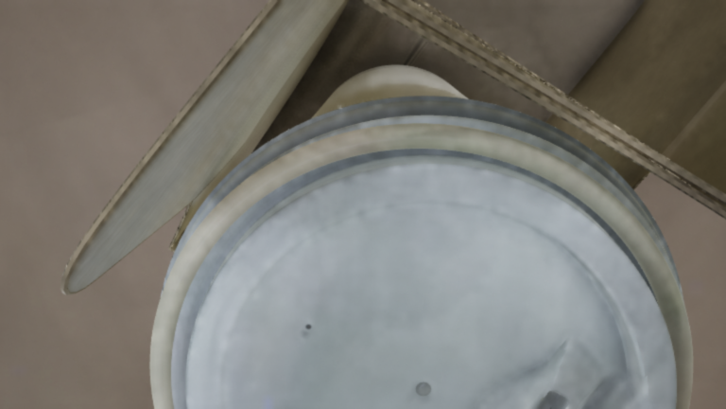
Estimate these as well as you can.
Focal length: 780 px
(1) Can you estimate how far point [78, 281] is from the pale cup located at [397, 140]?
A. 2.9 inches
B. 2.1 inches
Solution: B
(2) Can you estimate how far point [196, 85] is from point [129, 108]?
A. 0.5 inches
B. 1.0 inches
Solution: B
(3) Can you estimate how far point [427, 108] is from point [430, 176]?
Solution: 0.5 inches.
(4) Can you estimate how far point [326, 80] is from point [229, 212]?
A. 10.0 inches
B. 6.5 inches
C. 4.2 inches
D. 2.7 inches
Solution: B
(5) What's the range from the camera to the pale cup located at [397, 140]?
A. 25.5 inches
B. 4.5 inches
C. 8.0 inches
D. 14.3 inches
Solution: B
